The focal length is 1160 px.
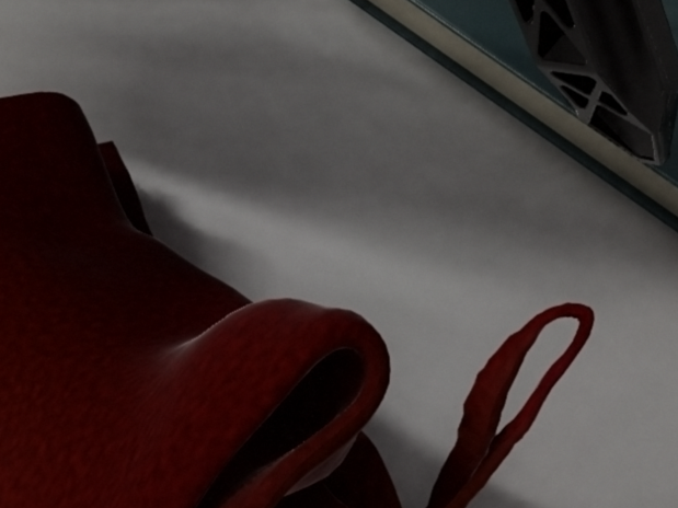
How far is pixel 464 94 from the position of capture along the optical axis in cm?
32.8

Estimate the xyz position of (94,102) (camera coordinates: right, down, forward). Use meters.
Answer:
(-0.064, -0.040, 0.303)

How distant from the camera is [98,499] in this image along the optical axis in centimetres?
16.6

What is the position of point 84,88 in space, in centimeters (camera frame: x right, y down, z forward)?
(-6.7, -4.4, 30.7)

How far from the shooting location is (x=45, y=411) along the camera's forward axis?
0.182m

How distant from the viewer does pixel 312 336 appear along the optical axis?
0.166 meters

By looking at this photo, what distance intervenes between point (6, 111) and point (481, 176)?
12.6cm

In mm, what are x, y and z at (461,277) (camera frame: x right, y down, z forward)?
(28, 6, 271)

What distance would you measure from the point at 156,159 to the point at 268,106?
0.039 metres

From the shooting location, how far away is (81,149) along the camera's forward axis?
231mm

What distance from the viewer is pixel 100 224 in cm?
22.2

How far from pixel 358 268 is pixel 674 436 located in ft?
0.255

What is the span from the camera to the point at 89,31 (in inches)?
12.88

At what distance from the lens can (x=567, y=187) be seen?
0.302m

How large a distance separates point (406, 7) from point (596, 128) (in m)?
0.103

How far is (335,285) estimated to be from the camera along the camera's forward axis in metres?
0.263

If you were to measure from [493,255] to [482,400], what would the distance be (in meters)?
0.100
